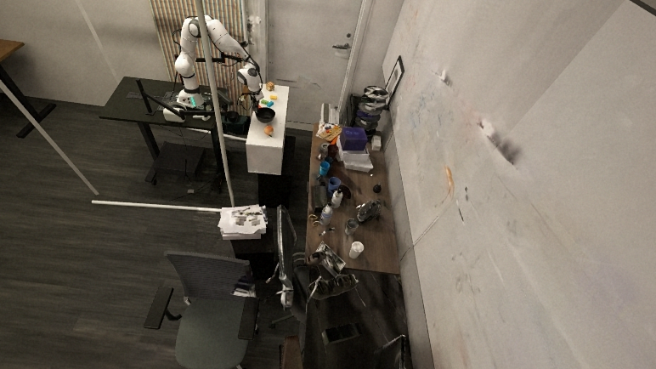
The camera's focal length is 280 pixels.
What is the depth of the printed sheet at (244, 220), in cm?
199.8
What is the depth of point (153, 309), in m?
1.479
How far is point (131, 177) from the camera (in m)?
3.005
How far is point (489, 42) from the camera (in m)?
1.196
